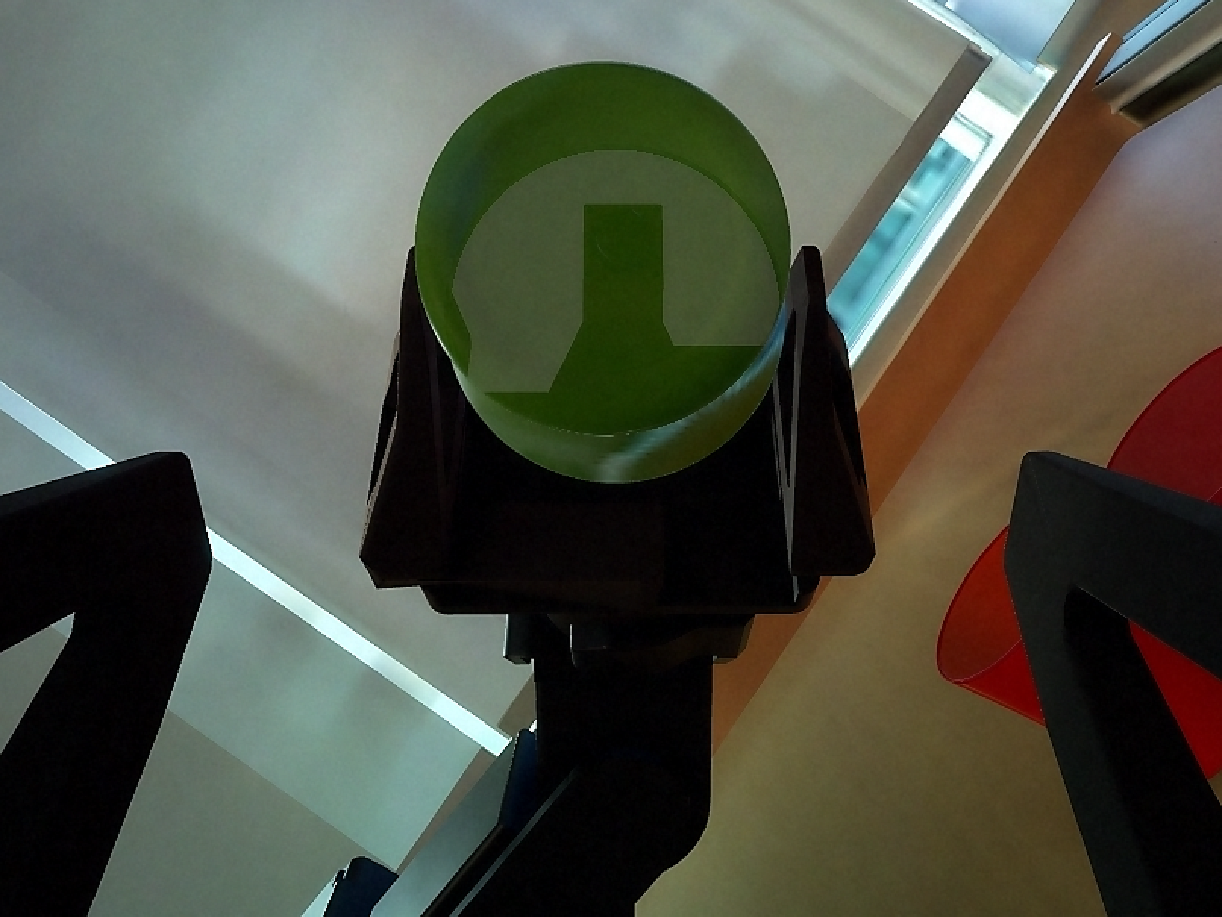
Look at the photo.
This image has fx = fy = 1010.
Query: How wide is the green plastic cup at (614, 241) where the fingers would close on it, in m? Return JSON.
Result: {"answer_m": 0.054}
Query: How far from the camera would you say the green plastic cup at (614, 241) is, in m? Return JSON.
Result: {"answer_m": 0.146}
